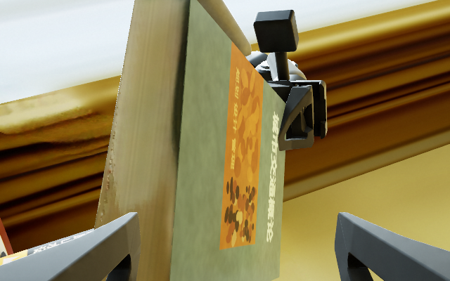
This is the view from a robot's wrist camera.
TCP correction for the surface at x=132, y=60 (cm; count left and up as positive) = 5.5, 3.1
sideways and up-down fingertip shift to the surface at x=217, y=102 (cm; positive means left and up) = 0.9, 0.1
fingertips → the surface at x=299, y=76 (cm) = 40.4
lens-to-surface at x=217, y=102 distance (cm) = 26.5
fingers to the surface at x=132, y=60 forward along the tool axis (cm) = 11.4
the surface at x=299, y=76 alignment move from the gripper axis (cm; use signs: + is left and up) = -8.6, -4.8
